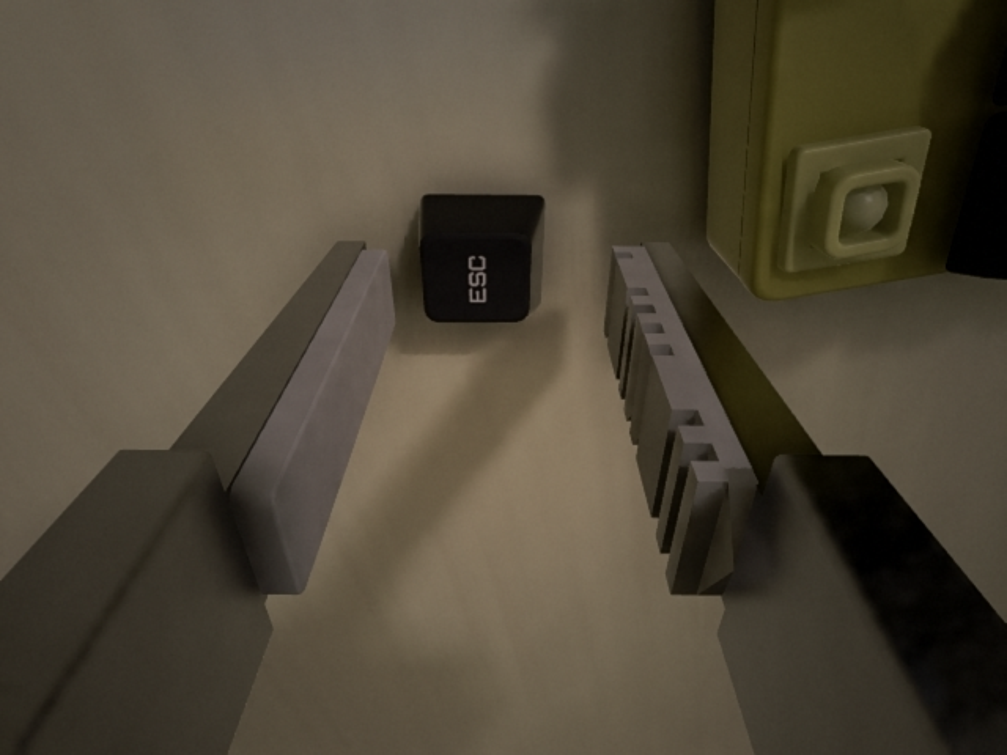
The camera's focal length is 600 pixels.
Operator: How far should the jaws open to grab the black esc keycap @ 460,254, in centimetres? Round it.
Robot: Approximately 2 centimetres.
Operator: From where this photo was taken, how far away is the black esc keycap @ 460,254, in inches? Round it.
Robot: I'd say 3 inches.
